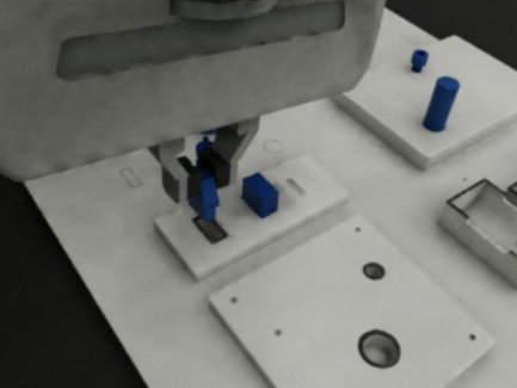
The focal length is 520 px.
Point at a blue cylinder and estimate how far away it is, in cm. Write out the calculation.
Location: (435, 123)
Opposite edges: (432, 131), (450, 77)
Size in pixels = sqrt((450 - 432)^2 + (131 - 77)^2) = 57 px
Actual size ≈ 3.9 cm
Depth = focal length * actual size / size in pixels = 520 * 3.9 / 57 = 35.6 cm
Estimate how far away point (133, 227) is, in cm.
31.8
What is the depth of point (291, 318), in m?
0.27
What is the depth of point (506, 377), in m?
0.27
